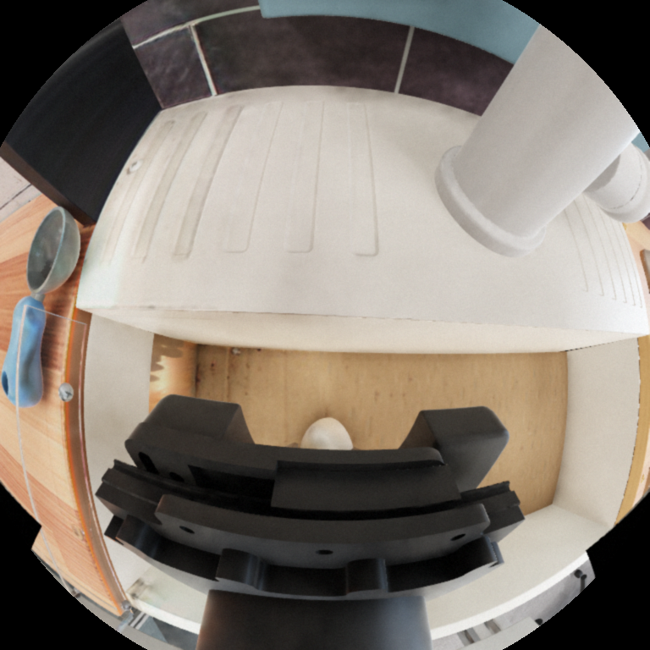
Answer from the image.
How far is the point at (x=541, y=489) from where the picture was taken? Give it in millimetres. Just the number.
Answer: 133
From where this photo was taken, how far away is the point at (x=341, y=361)? Give it in millimetres. Just the number.
Answer: 166
the camera and the point at (x=305, y=201) less than 100 mm apart? (Y/N)
Answer: Y
